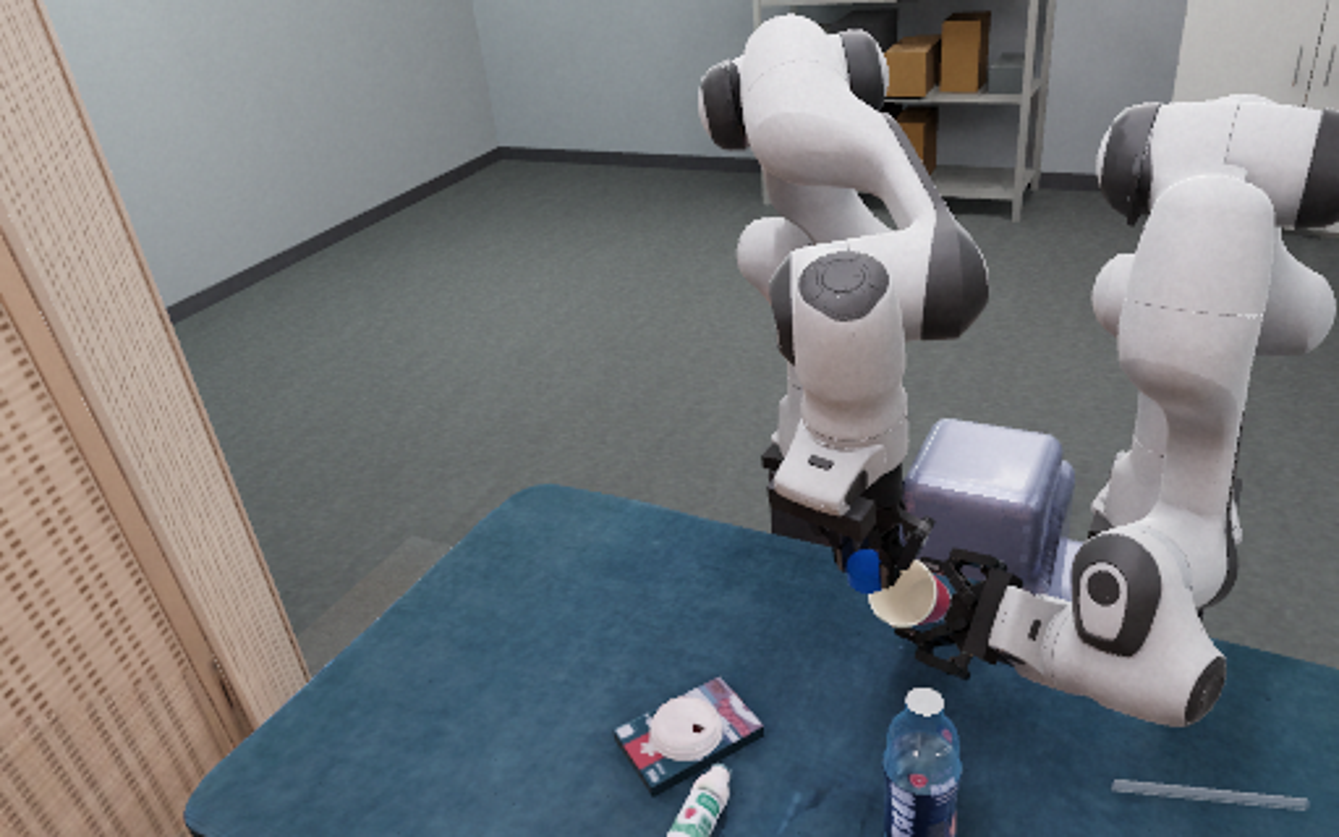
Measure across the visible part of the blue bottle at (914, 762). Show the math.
Physical span ~ 7.3 cm
Edge pixels: (881, 762), (961, 762)
Span in pixels = 961 - 881 = 80 px
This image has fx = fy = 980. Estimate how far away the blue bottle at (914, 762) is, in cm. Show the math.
Depth = focal length * physical span / span in pixels = 980 * 7.3 / 80 = 89.4 cm
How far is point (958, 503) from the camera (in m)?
1.46
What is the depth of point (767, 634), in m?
1.26
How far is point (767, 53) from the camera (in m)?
0.98
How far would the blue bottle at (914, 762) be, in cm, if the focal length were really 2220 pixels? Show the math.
Depth = focal length * physical span / span in pixels = 2220 * 7.3 / 80 = 202.6 cm
